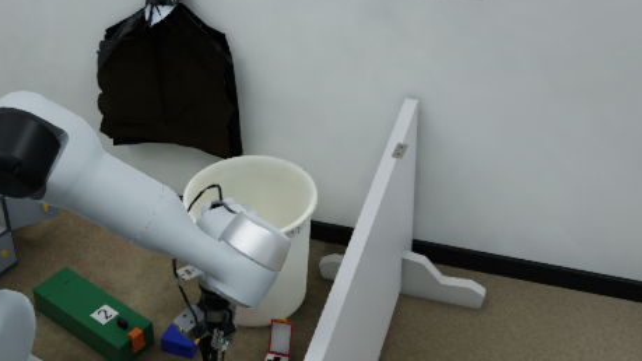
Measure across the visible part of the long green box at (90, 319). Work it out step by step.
Actual size ≈ 10.4 cm
Edges: (78, 339), (108, 293)
Size in the image = √((108 - 78)² + (339 - 293)²) = 55 px
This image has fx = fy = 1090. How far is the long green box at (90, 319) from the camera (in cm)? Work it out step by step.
Distance = focal length × actual size / size in the image = 1090 × 10.4 / 55 = 206.1 cm
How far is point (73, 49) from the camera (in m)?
2.36
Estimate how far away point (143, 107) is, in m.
2.30
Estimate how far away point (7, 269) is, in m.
2.33
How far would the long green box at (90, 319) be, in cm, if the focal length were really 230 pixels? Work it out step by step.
Distance = focal length × actual size / size in the image = 230 × 10.4 / 55 = 43.5 cm
